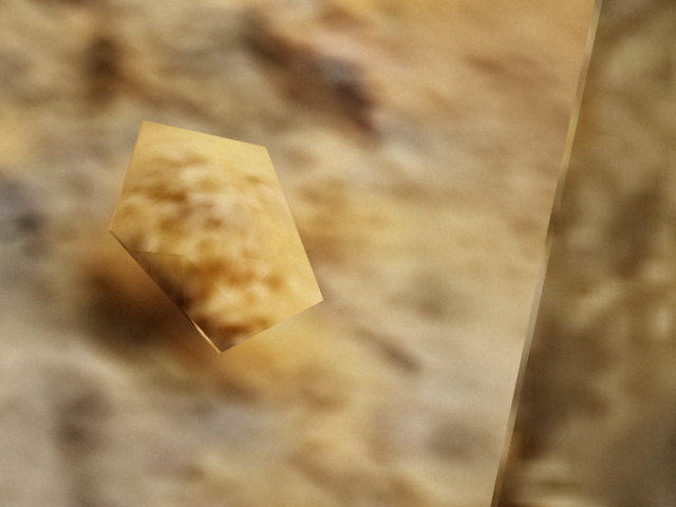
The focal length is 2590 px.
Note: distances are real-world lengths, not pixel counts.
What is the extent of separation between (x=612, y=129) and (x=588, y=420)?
0.198ft

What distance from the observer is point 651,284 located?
0.48 metres

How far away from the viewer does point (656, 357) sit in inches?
19.21

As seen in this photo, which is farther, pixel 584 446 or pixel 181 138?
pixel 181 138

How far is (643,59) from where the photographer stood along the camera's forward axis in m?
0.46

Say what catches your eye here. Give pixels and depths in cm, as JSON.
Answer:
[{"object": "stone", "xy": [188, 183], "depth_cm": 56.7}]

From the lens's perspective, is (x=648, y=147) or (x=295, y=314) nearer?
(x=648, y=147)

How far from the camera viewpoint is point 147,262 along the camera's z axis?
55.6 centimetres

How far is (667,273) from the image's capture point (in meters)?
0.48

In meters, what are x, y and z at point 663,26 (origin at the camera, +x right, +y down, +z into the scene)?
(0.058, -0.040, 0.458)

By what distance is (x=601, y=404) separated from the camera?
19.31 inches

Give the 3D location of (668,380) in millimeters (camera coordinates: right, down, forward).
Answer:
(63, 24, 491)

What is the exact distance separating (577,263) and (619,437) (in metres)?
0.04

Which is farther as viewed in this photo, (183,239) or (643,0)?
(183,239)

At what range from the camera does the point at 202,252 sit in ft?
1.80

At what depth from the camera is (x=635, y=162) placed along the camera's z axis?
46.9 cm

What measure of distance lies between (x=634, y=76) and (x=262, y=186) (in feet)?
0.45

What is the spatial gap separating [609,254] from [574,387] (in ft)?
0.09
